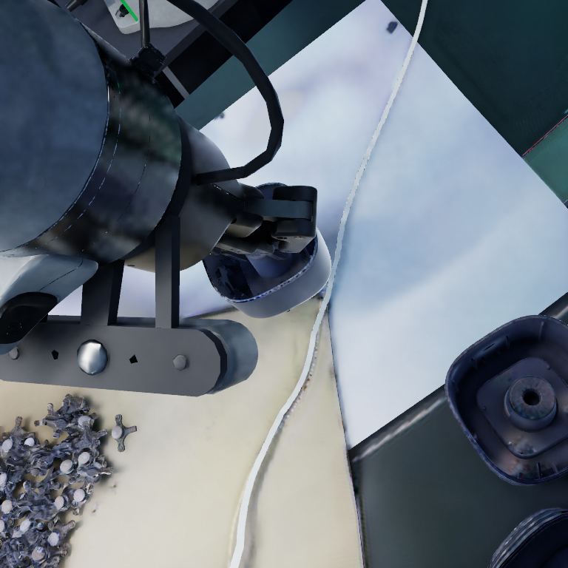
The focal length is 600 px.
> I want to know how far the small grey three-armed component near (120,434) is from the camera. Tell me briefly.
Estimated at 20.5 inches.
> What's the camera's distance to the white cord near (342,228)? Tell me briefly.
It's roughly 20.4 inches from the lens.
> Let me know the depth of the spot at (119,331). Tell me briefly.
Depth: 9.6 inches.
